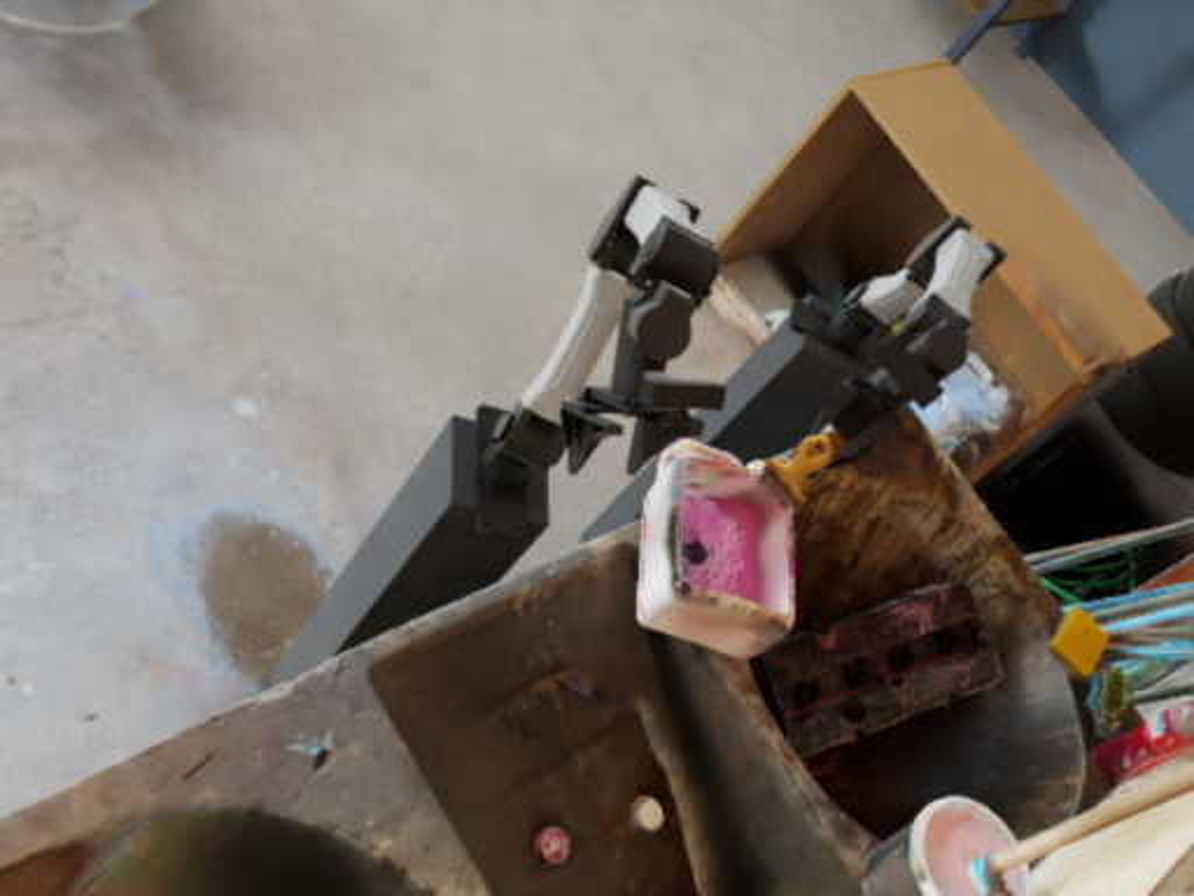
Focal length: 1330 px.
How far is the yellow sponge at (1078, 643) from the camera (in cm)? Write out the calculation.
True size ~ 7.9 cm
Opposite edges: (1059, 626), (1098, 661)
Size in the image = sqrt((1098 - 1059)**2 + (661 - 626)**2) = 52 px
Distance from the camera = focal length * true size / size in the image = 1330 * 7.9 / 52 = 202.1 cm
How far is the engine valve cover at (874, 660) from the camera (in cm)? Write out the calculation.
True size ~ 18.1 cm
Opposite edges: (853, 611), (899, 720)
Size in the image = sqrt((899 - 853)**2 + (720 - 611)**2) = 118 px
Distance from the camera = focal length * true size / size in the image = 1330 * 18.1 / 118 = 204.0 cm
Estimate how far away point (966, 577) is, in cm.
219.3
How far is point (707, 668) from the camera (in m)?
1.77
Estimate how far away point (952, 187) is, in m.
2.96
